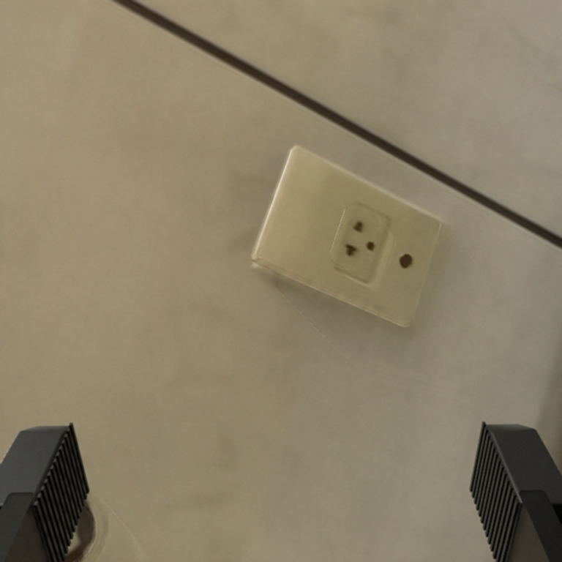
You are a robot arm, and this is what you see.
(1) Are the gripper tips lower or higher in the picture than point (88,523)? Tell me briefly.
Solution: In the picture, the gripper tips appear higher than point (88,523).
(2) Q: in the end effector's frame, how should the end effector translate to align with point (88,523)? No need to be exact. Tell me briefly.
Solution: Approximately 10 centimetres left and 18 centimetres down.
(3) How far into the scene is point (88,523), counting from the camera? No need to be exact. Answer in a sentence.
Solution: Its depth is about 31 centimetres.
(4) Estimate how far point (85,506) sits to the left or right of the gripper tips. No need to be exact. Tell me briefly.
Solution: For point (85,506): 10 centimetres left.
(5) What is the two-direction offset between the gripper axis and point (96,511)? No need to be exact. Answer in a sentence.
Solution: Move the gripper 10 centimetres left and 18 centimetres down.
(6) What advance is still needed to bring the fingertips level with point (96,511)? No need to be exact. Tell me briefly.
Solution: 13 centimetres.
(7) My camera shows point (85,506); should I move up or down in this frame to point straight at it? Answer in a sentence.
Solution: That's a move down.
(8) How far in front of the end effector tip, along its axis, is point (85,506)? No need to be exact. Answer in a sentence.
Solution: I'd say 13 centimetres.
